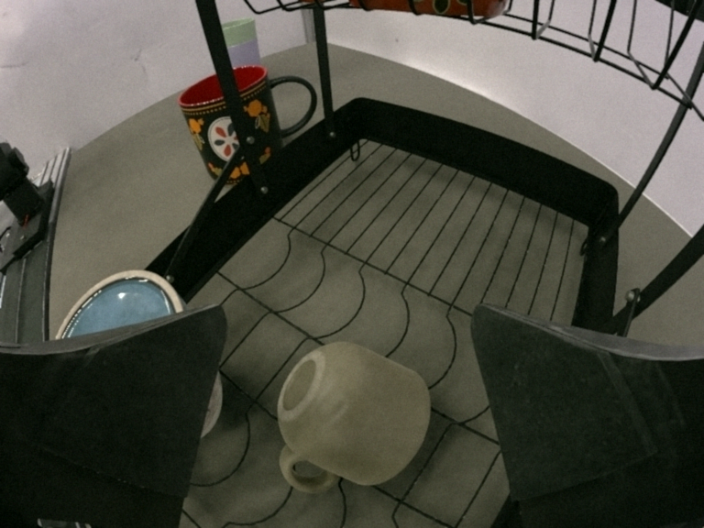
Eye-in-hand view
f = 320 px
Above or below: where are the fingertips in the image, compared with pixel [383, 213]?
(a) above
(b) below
(b)
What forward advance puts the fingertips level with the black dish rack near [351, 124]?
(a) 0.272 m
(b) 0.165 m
(a)
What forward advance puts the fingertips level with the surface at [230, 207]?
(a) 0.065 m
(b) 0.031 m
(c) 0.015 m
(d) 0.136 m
(d)
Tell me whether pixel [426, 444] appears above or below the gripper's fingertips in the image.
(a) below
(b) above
(a)
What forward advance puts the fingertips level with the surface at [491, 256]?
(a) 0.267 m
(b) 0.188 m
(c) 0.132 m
(c)
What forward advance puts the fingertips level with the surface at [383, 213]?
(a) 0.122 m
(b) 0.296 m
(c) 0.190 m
(c)
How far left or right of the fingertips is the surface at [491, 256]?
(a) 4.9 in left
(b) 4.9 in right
(b)
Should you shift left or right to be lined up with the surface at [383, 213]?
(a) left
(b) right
(b)
